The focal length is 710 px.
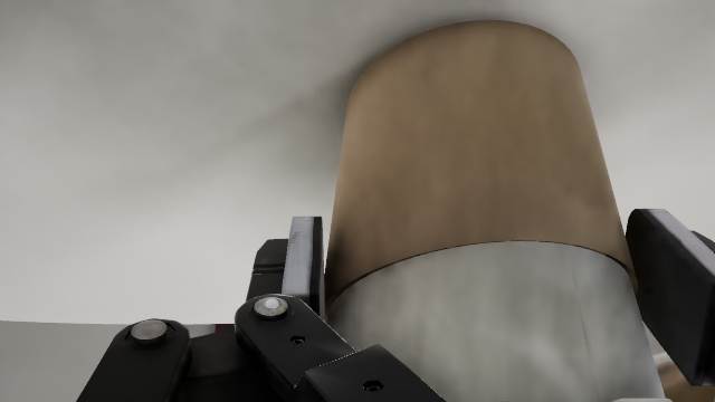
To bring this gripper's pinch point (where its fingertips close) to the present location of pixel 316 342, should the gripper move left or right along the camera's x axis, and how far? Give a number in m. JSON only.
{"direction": "left", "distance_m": 0.033}

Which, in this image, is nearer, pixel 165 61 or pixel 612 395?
pixel 612 395

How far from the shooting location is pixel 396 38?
0.165 meters

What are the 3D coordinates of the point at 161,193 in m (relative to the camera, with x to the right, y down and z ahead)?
(-0.061, -0.002, 0.221)

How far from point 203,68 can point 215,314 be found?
159 millimetres

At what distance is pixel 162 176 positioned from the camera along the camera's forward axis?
0.697 feet

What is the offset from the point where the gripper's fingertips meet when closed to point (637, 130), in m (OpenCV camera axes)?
(0.052, -0.029, 0.031)

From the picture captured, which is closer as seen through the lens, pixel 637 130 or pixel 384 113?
pixel 384 113

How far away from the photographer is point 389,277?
0.136 m

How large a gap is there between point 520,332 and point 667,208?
142 mm

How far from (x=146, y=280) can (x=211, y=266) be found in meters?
0.029

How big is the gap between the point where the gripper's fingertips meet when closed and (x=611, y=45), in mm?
57

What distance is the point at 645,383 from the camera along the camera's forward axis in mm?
127

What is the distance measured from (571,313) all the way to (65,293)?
0.721 feet

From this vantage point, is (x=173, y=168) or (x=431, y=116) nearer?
(x=431, y=116)

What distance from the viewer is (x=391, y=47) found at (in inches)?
6.61

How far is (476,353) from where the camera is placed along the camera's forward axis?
0.394 ft

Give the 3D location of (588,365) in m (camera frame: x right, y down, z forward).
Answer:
(0.039, 0.028, 0.121)

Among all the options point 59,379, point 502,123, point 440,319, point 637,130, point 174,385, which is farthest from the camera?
point 59,379

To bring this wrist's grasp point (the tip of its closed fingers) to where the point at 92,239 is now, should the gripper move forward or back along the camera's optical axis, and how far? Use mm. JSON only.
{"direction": "forward", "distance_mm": 75}

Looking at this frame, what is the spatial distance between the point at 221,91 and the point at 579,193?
9.0cm

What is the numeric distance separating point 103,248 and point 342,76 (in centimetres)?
12.3

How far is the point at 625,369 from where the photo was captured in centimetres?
12.5

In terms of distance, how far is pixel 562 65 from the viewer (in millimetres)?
162

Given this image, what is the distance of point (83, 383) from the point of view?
62.9 cm

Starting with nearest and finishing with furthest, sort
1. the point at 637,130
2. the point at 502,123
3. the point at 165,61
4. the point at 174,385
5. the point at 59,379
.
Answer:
the point at 174,385 < the point at 502,123 < the point at 165,61 < the point at 637,130 < the point at 59,379

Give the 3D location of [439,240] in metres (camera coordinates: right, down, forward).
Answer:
(0.015, 0.007, 0.134)
